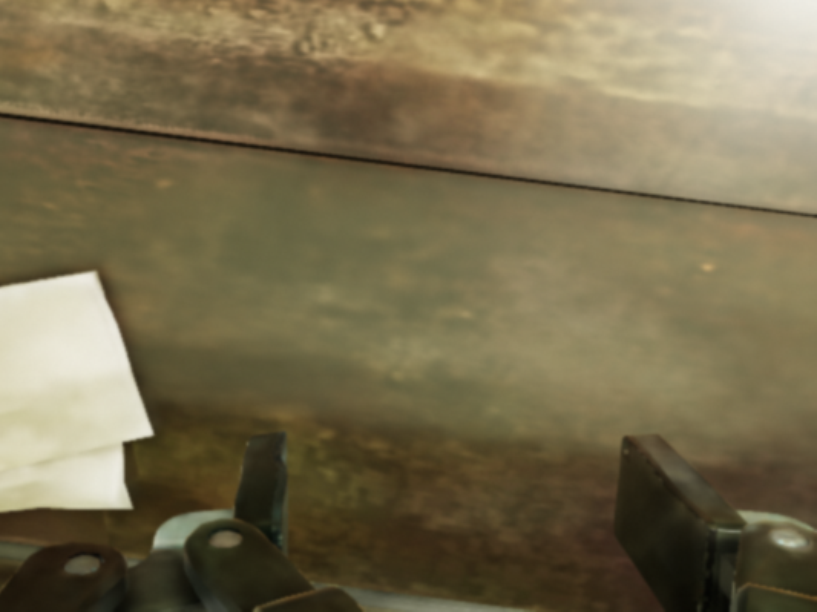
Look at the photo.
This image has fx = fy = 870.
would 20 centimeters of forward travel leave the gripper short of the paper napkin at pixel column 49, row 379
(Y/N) Y
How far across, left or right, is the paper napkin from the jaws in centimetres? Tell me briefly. About 15.2 centimeters left.
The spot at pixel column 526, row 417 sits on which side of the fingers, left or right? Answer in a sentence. I'd say right.
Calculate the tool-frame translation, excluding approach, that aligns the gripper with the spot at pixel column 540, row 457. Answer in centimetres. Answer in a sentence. Go 8.4 centimeters right and 10.5 centimeters down.
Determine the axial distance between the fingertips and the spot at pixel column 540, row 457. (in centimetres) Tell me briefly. About 23.1 centimeters along the axis.
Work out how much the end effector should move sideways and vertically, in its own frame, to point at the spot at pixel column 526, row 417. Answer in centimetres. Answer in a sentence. You'd move 7.6 centimeters right and 8.4 centimeters down.
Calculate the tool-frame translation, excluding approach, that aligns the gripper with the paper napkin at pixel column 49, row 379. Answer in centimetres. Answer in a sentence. You'd move 15.2 centimeters left and 6.6 centimeters down.
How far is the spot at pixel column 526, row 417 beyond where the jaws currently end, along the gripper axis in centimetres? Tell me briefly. 23.0 centimeters more.
